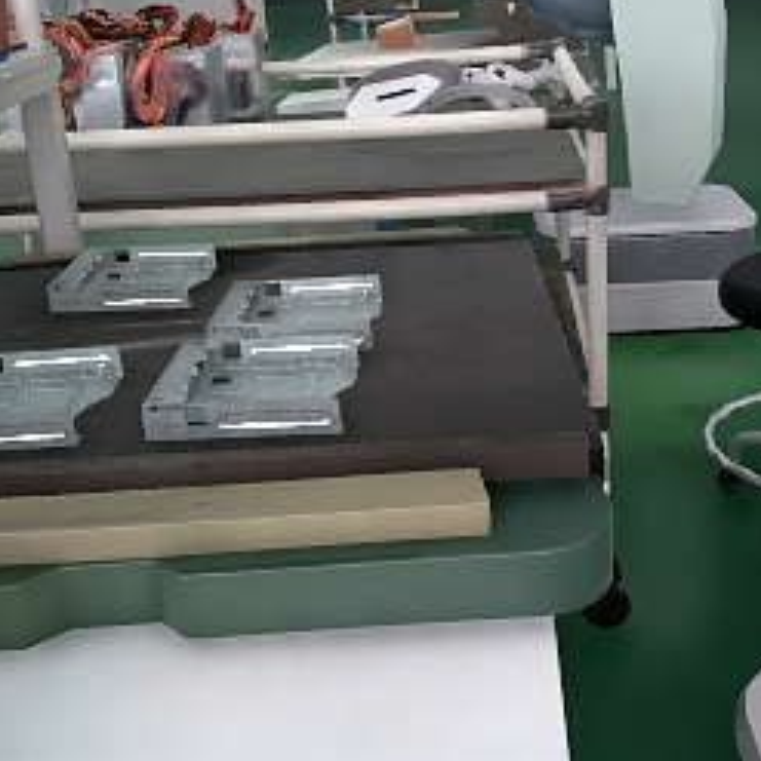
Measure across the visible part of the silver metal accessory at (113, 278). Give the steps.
Real size ≈ 13.9 cm
Edge pixels: (52, 280), (212, 275)
Size in pixels = √((212 - 52)² + (280 - 275)²) = 160 px
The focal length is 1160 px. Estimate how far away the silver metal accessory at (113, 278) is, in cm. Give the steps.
Distance from the camera = focal length · real size / size in pixels = 1160 · 13.9 / 160 = 100.8 cm
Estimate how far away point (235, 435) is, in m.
0.674
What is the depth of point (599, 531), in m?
0.579
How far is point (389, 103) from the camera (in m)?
1.942
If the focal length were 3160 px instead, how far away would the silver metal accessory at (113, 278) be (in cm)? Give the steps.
Distance from the camera = focal length · real size / size in pixels = 3160 · 13.9 / 160 = 274.5 cm
